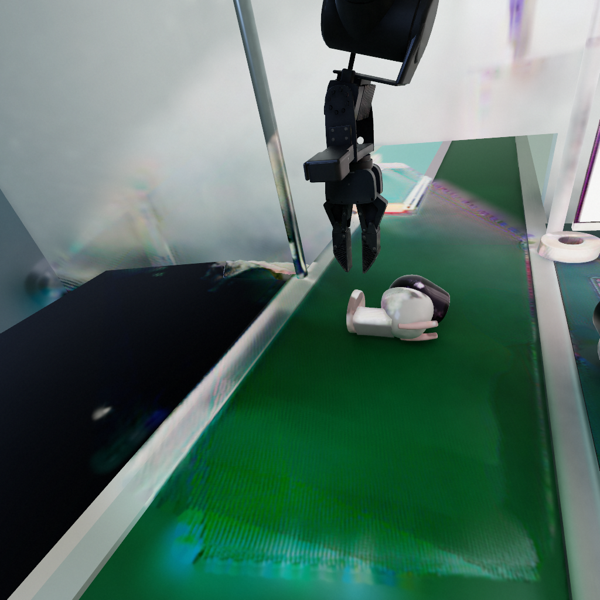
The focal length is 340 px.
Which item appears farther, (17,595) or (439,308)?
(439,308)

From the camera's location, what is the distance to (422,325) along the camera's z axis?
21.01 inches

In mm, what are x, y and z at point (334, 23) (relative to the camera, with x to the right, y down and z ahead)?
(42, -330, 408)

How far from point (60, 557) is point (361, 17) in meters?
0.696

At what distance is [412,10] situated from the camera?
37.3 cm

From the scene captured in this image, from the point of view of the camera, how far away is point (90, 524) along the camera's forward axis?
1.358 feet

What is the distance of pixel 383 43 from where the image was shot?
40.2 centimetres

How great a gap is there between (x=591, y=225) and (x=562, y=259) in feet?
0.245

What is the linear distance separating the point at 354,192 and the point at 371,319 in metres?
0.204

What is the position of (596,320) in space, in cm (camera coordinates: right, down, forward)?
(38.0, 2.7, 43.8)

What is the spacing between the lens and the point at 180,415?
1.749 ft

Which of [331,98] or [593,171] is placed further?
[593,171]

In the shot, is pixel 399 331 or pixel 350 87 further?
pixel 399 331

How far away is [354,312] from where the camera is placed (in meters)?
0.583

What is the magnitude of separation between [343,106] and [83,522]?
0.606 metres

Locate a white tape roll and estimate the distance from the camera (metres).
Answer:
(566, 251), 0.666 metres

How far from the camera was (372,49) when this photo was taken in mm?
416

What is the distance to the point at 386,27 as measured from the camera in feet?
1.276
